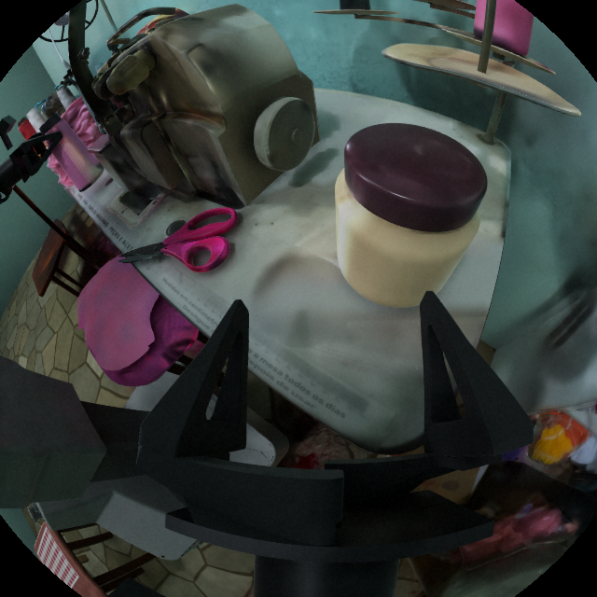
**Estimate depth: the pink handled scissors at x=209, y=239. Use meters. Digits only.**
0.224

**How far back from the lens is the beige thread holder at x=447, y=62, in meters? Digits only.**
0.093

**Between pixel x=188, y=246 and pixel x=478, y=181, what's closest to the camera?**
pixel x=478, y=181

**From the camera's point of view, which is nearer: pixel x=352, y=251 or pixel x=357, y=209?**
pixel x=357, y=209

